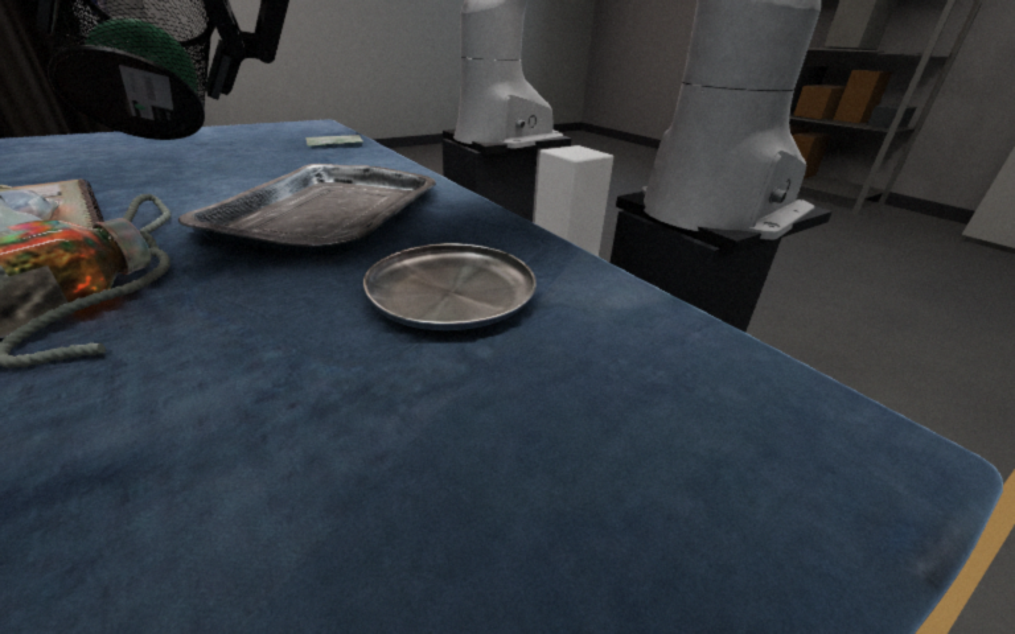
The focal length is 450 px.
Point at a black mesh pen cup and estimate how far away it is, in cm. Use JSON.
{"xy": [74, 74], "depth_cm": 28.6}
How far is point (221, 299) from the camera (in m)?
0.35
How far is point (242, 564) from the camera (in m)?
0.18
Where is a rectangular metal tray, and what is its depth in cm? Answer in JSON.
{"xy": [335, 226], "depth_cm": 48.4}
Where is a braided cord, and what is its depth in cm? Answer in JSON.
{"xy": [25, 329], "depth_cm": 29.2}
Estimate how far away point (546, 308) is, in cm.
35.7
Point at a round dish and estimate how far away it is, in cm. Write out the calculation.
Pixel: (436, 288)
Endpoints: (363, 286), (536, 286)
Size in the image = 536 - 363 = 173 px
Actual size ~ 13.9 cm
Distance = focal length * actual size / size in the image = 450 * 13.9 / 173 = 36.2 cm
